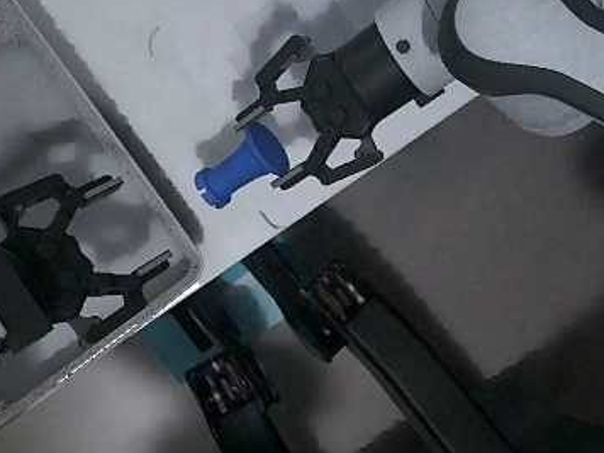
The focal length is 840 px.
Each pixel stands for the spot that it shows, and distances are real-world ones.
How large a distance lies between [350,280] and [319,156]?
1.504 feet

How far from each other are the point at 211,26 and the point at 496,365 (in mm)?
1090

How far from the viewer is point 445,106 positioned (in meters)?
1.013

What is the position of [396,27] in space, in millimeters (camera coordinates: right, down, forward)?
(78, -163, 693)

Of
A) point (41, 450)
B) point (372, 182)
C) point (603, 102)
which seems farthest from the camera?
point (372, 182)

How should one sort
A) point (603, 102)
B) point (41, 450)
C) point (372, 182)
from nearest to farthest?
point (603, 102), point (41, 450), point (372, 182)

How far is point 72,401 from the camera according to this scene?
5.411 feet

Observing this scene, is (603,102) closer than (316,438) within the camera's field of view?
Yes

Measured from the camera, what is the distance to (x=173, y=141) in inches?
37.90

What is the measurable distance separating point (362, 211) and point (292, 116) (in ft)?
2.615

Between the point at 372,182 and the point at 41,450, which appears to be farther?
the point at 372,182

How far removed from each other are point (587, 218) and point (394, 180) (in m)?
0.451

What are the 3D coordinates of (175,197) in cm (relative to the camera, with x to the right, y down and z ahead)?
(-14.1, -3.2, 95.7)

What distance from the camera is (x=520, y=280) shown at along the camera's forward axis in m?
1.802

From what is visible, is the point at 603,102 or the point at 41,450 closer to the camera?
the point at 603,102

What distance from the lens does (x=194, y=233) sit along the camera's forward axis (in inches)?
37.68

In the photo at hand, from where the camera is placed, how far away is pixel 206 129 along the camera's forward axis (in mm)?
969

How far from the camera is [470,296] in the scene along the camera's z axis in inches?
70.18

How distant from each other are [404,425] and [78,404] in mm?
658

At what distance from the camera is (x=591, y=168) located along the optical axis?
6.062ft

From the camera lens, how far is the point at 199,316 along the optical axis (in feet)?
4.790

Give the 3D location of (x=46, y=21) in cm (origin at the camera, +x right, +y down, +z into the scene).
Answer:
(-27.9, -22.4, 95.4)

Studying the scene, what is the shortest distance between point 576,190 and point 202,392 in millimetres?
1058
